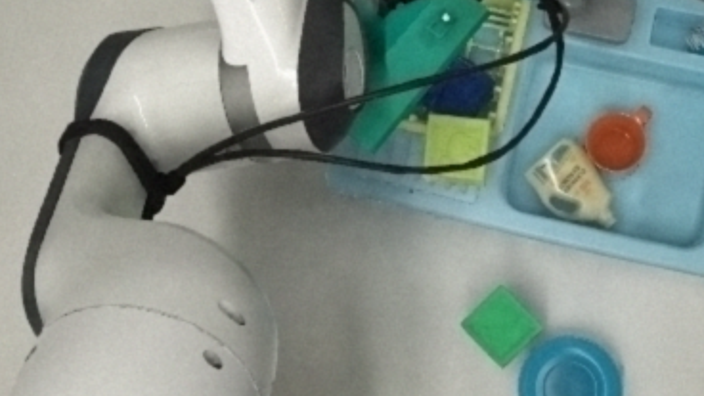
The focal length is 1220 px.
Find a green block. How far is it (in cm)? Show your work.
Location: (504, 324)
Endpoints: (479, 304), (522, 347)
Apparent size = √((522 − 479)² + (347 − 304)²) = 61 px
Actual size ≈ 5.5 cm
Depth = focal length × actual size / apparent size = 1220 × 5.5 / 61 = 110.0 cm
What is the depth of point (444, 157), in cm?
104.5
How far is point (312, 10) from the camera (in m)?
0.740
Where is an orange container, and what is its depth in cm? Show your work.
Location: (611, 148)
Endpoints: (585, 148), (646, 136)
Apparent size = √((646 − 585)² + (148 − 136)²) = 62 px
Actual size ≈ 5.9 cm
Depth = focal length × actual size / apparent size = 1220 × 5.9 / 62 = 116.1 cm
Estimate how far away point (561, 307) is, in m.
1.213
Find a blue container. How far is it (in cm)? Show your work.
Location: (553, 375)
Endpoints: (518, 389), (623, 389)
Apparent size = 623 − 518 = 105 px
Actual size ≈ 9.8 cm
Depth = focal length × actual size / apparent size = 1220 × 9.8 / 105 = 113.9 cm
